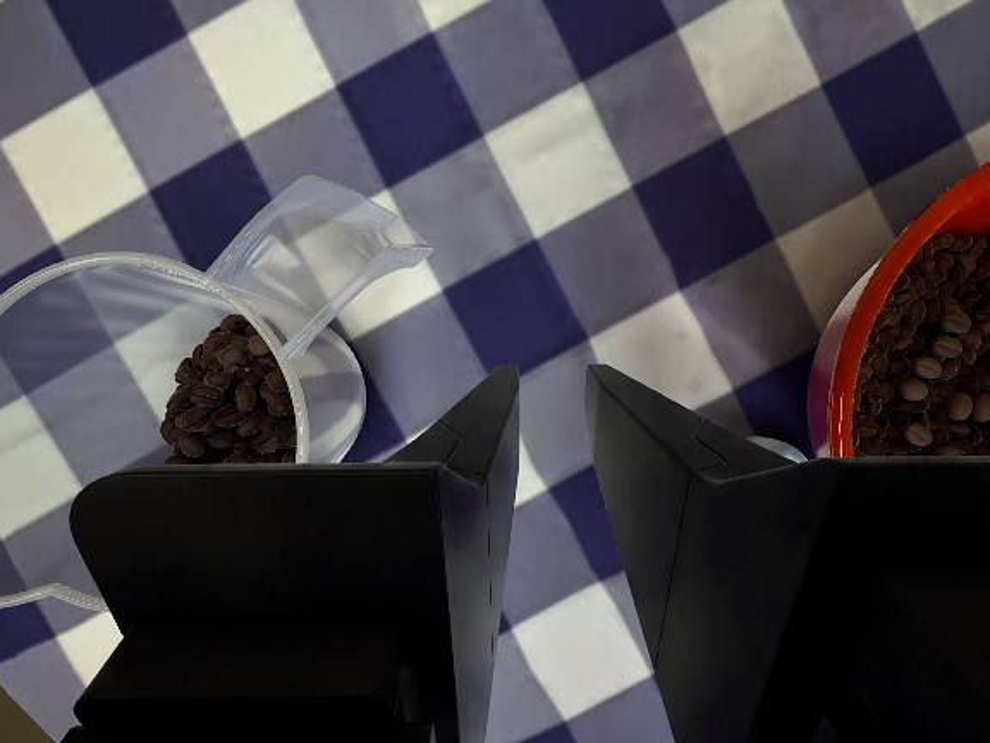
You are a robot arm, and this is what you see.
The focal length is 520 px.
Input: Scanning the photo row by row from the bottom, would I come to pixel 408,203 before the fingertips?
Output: no
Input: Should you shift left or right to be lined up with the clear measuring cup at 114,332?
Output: left
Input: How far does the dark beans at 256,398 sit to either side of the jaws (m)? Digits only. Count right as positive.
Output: -0.095
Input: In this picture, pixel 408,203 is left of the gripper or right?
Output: left
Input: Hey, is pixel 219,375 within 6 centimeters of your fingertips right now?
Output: no
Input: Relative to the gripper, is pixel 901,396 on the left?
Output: no
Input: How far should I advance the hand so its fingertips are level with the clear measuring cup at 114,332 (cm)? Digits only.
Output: 3.9
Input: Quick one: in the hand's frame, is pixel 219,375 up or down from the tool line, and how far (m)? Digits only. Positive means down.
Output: 0.022
